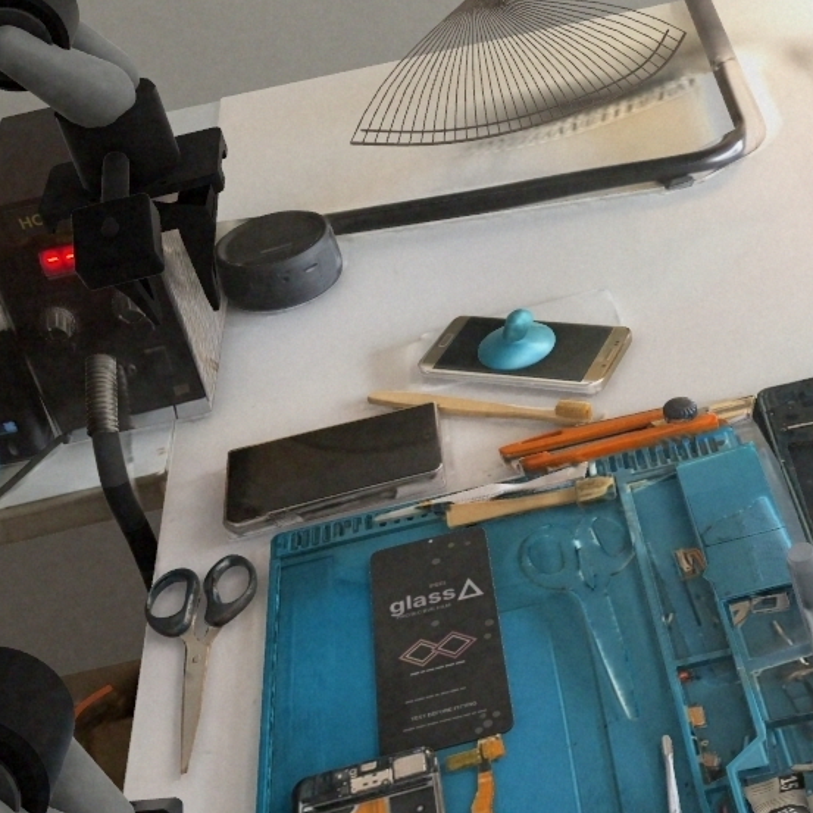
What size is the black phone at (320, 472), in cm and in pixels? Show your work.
Actual span ≈ 14.1 cm
Edge pixels: (225, 496), (442, 443)
Apparent span = sqrt((442 - 225)^2 + (496 - 443)^2) = 223 px
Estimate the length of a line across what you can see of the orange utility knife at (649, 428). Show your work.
Actual span ≈ 16.5 cm
Edge pixels: (505, 468), (755, 400)
Apparent span = sqrt((755 - 505)^2 + (468 - 400)^2) = 259 px
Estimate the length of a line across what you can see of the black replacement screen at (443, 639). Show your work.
Actual span ≈ 7.2 cm
Edge pixels: (373, 651), (501, 631)
Apparent span = sqrt((501 - 373)^2 + (651 - 631)^2) = 130 px
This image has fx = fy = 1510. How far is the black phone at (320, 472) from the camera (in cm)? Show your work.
Depth = focal length * actual span / apparent span = 1510 * 14.1 / 223 = 95.5 cm
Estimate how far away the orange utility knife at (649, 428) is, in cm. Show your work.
Depth = focal length * actual span / apparent span = 1510 * 16.5 / 259 = 96.2 cm
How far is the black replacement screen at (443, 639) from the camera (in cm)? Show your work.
Depth = focal length * actual span / apparent span = 1510 * 7.2 / 130 = 83.6 cm
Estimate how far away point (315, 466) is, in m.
0.971
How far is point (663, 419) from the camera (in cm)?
96.4
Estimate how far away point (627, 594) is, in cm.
84.4
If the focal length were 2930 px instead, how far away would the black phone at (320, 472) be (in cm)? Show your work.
Depth = focal length * actual span / apparent span = 2930 * 14.1 / 223 = 185.3 cm
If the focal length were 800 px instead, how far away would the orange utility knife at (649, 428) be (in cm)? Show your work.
Depth = focal length * actual span / apparent span = 800 * 16.5 / 259 = 51.0 cm
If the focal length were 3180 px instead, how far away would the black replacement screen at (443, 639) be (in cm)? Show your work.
Depth = focal length * actual span / apparent span = 3180 * 7.2 / 130 = 176.1 cm
